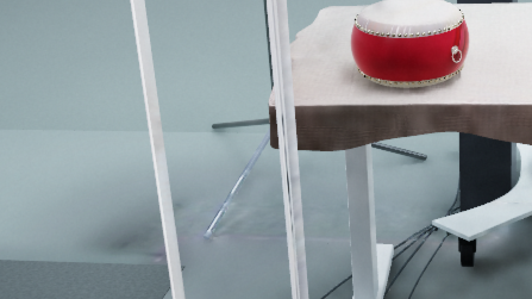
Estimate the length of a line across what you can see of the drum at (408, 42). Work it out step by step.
Actual size ≈ 23.2 cm
Opposite edges: (351, 46), (469, 38)
Size in pixels = √((469 - 351)² + (46 - 38)²) = 118 px
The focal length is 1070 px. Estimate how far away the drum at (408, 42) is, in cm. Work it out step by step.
Distance = focal length × actual size / size in pixels = 1070 × 23.2 / 118 = 210.4 cm
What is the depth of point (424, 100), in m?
2.04
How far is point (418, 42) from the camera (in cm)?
204.6
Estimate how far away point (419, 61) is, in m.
2.05
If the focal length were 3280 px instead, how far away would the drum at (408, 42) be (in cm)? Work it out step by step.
Distance = focal length × actual size / size in pixels = 3280 × 23.2 / 118 = 644.9 cm
